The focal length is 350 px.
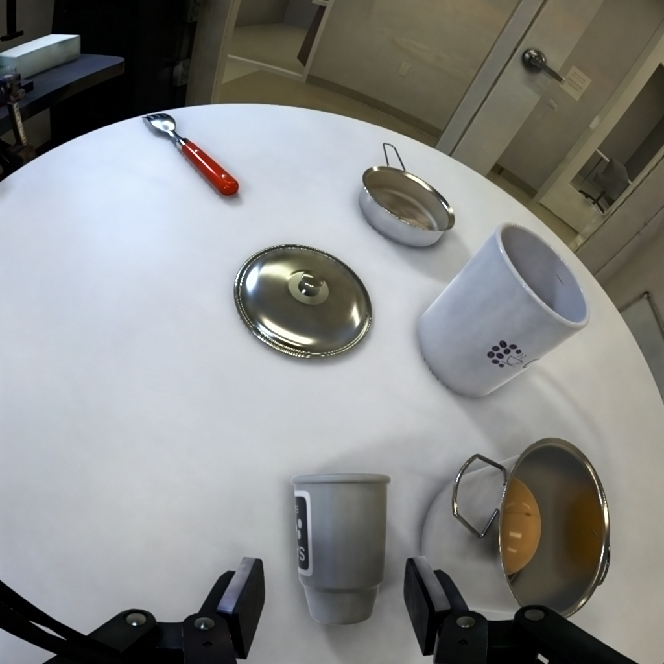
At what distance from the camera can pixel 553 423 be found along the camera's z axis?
248 millimetres

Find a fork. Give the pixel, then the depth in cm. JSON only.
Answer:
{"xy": [201, 163], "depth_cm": 26.3}

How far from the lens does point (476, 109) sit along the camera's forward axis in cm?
102.0

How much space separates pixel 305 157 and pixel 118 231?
0.696 feet

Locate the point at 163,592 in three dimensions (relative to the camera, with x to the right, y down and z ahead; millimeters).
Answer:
(-78, 120, 114)

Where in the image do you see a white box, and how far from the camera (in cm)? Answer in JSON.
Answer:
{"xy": [71, 48], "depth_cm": 26.2}

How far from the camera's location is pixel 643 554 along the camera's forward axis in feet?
0.66

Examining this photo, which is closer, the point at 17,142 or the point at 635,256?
the point at 17,142

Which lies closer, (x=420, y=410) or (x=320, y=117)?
(x=420, y=410)

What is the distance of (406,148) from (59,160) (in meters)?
0.44

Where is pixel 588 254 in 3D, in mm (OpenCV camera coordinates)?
(1209, -365, 1288)

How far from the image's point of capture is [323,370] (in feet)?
0.68

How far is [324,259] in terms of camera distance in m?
0.25

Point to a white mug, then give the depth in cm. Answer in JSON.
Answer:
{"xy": [460, 331], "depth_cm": 20.2}

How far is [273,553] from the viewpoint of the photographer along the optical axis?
0.467 ft

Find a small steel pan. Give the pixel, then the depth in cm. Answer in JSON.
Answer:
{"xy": [395, 214], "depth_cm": 32.6}

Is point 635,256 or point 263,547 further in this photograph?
point 635,256

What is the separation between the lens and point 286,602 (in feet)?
0.43

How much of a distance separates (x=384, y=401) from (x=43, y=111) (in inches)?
74.76

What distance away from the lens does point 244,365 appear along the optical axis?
0.19m

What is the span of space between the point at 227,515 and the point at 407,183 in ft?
1.12
